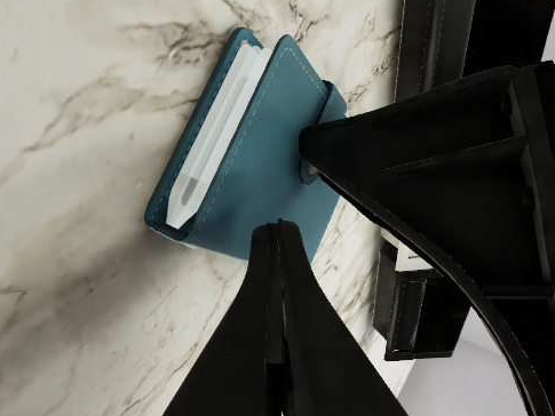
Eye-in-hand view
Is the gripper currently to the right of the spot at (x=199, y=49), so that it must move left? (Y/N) Y
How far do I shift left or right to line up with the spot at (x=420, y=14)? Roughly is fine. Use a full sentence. Lining my fingers up with the spot at (x=420, y=14) takes a sideways move of 0.10 m to the right.
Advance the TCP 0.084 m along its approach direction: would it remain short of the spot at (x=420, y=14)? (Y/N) Y
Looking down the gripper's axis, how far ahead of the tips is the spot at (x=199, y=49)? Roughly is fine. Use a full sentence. Along where the gripper points, the separation between its tips and the spot at (x=199, y=49) is 0.05 m.
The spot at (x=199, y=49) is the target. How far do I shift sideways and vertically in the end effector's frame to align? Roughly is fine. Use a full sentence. The gripper should go 0.03 m to the left and 0.06 m up.
